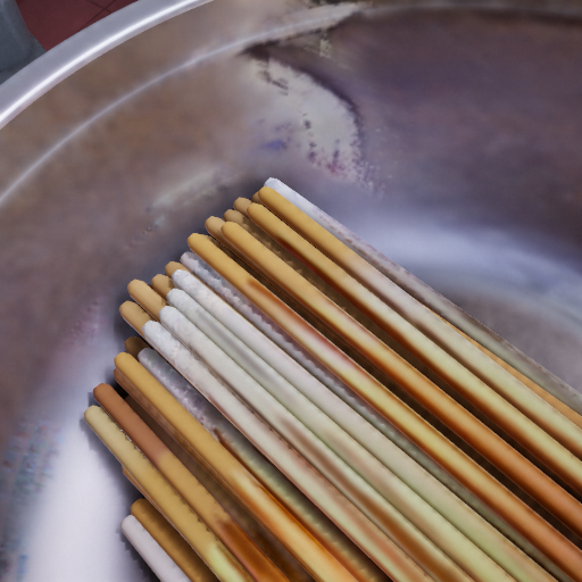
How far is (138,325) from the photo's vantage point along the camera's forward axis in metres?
0.209

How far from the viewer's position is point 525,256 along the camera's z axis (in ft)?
0.812

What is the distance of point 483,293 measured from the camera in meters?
0.245

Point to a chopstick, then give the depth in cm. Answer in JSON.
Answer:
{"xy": [231, 271], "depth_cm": 21.2}

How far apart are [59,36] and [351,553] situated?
162.0cm

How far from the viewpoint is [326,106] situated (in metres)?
0.225

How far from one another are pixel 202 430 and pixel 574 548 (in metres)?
0.103

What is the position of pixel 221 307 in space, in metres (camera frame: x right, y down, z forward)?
(-0.021, 0.005, 0.205)

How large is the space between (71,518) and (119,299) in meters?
0.068

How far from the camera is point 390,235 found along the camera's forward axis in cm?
25.0

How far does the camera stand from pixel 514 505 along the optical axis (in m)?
0.178

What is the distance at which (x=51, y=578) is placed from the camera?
192 millimetres

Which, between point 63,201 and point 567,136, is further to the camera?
point 567,136

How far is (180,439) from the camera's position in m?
0.202

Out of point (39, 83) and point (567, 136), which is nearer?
point (39, 83)

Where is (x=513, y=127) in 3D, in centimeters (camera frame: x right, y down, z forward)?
(7.6, -5.6, 23.5)

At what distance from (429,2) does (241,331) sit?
109 mm

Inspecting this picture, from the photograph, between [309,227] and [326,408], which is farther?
[309,227]
